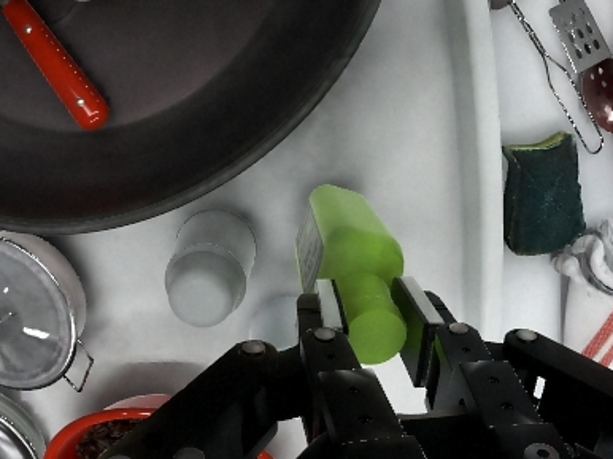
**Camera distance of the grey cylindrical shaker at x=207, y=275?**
It's about 20.7cm away.

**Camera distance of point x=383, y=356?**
It's about 15.3cm away.

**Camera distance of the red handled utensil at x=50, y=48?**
It's about 22.1cm away.

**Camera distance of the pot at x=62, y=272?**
It's about 25.7cm away.

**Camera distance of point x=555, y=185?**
It's about 26.5cm away.

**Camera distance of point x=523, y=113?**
It's about 26.8cm away.

